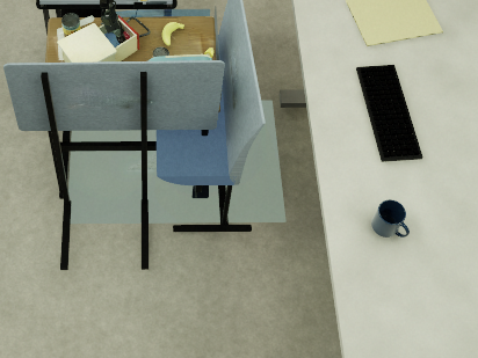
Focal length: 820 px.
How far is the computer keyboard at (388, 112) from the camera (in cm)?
274.7
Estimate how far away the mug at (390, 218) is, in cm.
243.8
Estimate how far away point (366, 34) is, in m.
2.84
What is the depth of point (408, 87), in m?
2.72
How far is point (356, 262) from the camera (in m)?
2.38
